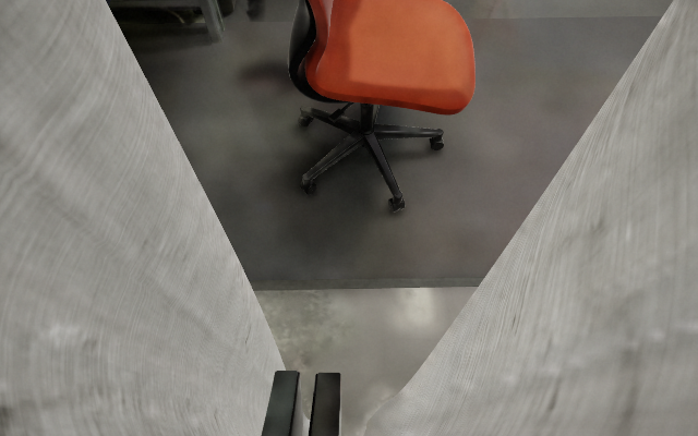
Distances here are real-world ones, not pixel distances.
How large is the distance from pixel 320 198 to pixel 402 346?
2.136ft

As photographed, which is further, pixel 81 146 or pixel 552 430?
pixel 81 146

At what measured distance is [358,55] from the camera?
4.208 ft

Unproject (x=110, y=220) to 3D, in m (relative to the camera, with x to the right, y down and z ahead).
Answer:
(-0.045, 0.001, 0.079)

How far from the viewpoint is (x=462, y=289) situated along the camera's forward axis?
148.9 cm

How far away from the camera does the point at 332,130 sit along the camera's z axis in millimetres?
1854

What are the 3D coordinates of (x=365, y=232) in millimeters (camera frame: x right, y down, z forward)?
(65, 57, 1603)

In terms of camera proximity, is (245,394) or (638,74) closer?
(638,74)

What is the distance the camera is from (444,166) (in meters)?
1.754

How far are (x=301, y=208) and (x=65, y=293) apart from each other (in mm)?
1595

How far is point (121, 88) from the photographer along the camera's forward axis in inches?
3.05

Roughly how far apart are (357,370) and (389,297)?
10.74 inches

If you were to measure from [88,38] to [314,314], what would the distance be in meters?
1.431

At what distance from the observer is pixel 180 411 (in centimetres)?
11.0

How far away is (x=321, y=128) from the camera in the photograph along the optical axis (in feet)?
6.104

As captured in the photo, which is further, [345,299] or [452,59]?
[345,299]

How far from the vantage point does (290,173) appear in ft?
5.710
